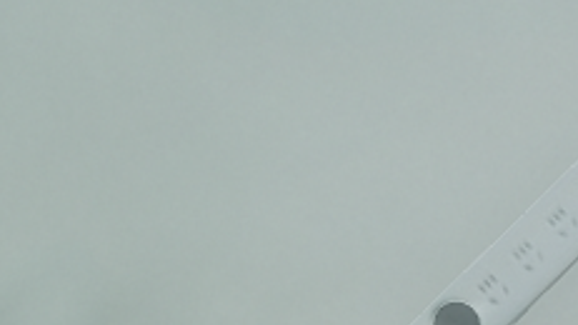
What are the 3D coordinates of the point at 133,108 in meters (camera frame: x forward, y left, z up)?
(2.069, 0.138, 0.048)

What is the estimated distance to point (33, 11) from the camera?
2098 mm

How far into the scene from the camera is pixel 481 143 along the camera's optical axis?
6.674 ft

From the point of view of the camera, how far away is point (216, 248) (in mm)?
2035

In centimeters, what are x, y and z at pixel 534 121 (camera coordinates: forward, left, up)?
(203.4, -21.4, 3.6)

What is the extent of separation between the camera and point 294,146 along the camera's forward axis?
6.721 ft

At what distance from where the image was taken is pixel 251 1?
2.081 m

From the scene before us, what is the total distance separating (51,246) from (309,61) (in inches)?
11.08

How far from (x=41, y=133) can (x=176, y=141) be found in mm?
122

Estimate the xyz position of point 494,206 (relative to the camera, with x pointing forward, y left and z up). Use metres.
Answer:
(2.021, -0.178, -0.038)

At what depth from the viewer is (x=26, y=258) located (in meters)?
2.048

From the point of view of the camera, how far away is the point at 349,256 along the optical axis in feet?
6.637

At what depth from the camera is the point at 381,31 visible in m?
2.064

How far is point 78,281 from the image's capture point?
80.30 inches
